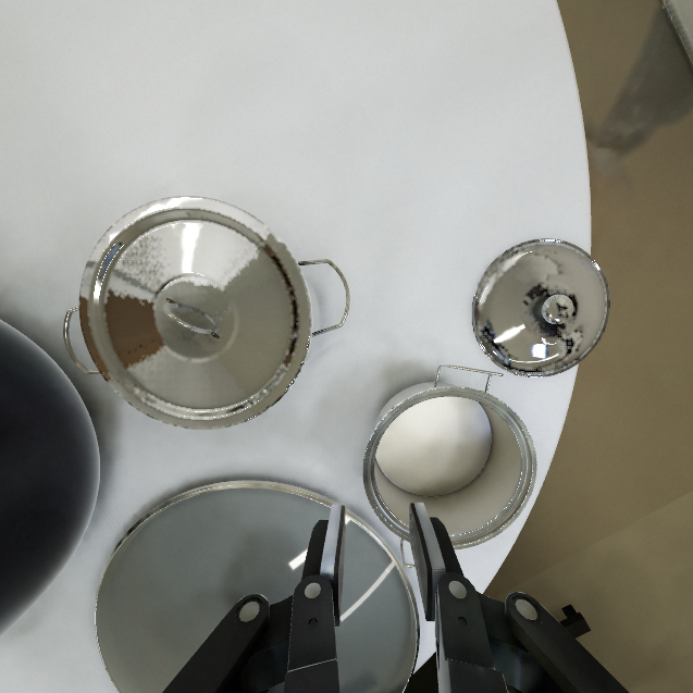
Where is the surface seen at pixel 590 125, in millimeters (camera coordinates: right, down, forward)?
(770, -689, 776)

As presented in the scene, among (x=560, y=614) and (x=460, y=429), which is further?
(x=560, y=614)

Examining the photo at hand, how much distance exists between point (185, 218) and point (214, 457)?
0.160 meters

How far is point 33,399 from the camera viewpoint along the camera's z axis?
0.157 metres

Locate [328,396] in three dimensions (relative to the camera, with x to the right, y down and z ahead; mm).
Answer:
(-11, 35, 187)

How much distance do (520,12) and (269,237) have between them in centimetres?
21.1

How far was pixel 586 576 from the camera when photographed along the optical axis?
3.096ft

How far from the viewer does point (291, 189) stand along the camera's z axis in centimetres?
17.3

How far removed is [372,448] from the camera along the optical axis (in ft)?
0.494

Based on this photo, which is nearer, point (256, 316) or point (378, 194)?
point (256, 316)

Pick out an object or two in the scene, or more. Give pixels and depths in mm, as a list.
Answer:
- small steel pot [420,461]: 186 mm

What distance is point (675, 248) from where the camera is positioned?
2.605ft

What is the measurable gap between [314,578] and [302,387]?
11.1 cm

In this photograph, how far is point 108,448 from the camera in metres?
0.202

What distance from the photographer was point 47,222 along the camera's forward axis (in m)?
0.187

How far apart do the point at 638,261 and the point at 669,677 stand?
5.430ft

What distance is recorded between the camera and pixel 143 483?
0.669 ft

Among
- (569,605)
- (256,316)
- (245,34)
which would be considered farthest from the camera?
(569,605)
